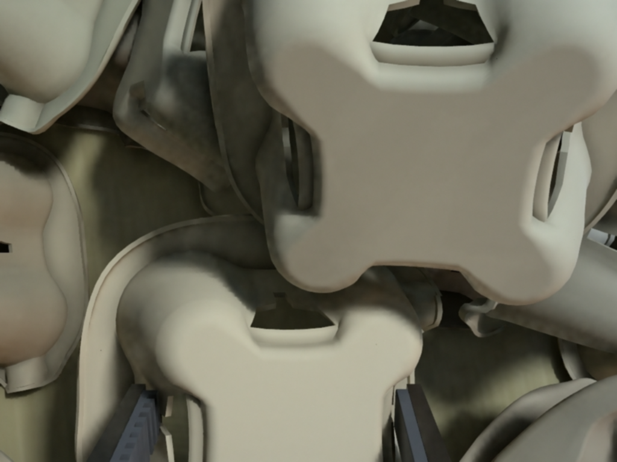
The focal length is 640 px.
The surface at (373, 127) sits 4.6 inches from the camera.
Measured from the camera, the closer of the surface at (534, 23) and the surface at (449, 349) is the surface at (534, 23).
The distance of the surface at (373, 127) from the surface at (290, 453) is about 3.1 inches.
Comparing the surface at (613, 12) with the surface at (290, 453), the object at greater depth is the surface at (290, 453).
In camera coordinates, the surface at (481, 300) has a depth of 7.9 inches.
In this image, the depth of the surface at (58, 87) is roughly 8.6 inches.
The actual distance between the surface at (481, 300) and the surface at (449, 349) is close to 2.8 inches.
